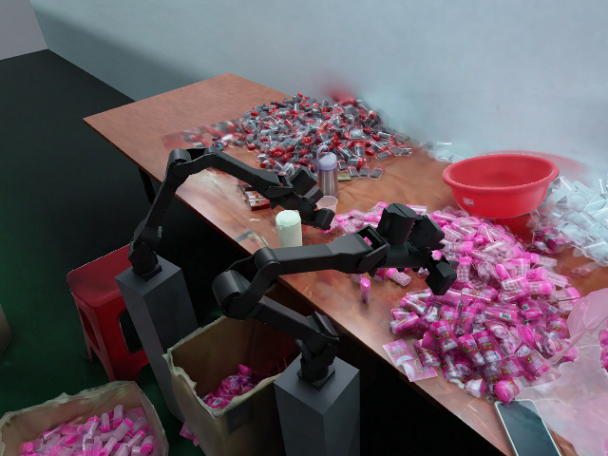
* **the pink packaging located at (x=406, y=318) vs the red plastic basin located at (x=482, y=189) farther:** red plastic basin
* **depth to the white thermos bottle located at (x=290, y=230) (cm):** 127
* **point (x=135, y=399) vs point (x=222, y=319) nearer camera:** point (x=222, y=319)
